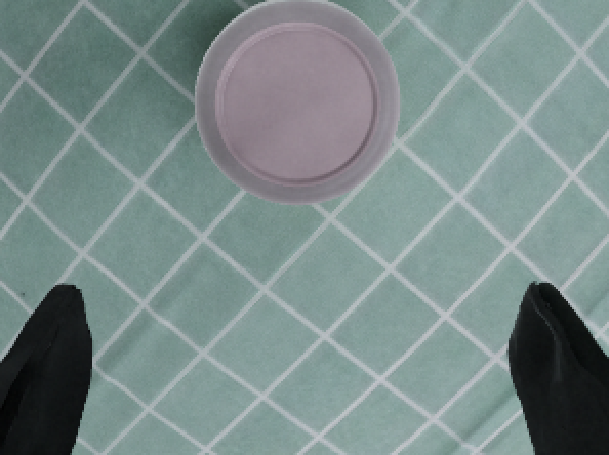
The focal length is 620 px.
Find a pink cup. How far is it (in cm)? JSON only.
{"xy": [275, 66], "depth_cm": 16.5}
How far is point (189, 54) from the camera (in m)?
0.28
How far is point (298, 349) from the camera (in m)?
0.30
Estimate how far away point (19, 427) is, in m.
0.10
